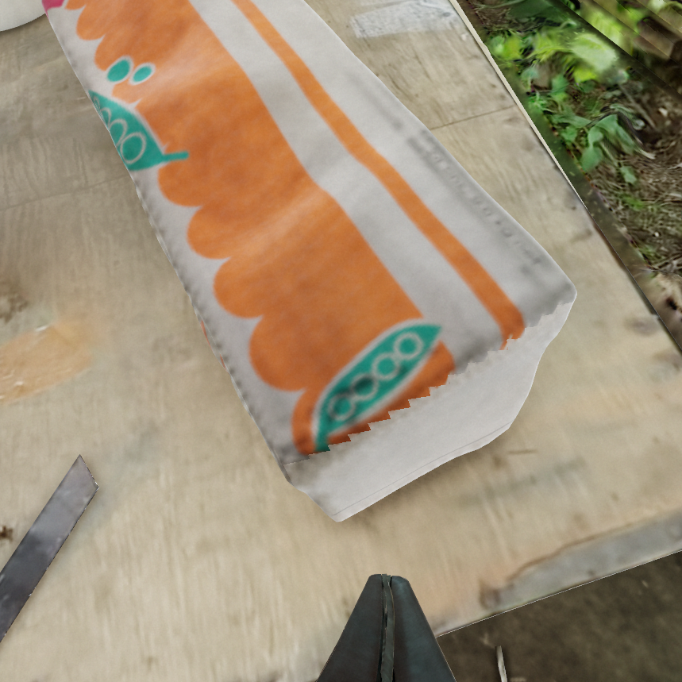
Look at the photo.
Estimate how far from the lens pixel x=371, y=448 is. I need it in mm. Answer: Roughly 135 millimetres.
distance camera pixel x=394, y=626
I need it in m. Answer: That's 0.074 metres.
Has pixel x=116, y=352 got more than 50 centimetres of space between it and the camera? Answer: No.
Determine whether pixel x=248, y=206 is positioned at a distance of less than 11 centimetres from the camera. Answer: No.
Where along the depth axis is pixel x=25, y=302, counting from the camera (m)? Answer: The depth is 0.282 metres.
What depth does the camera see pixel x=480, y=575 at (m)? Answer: That's 0.199 metres.
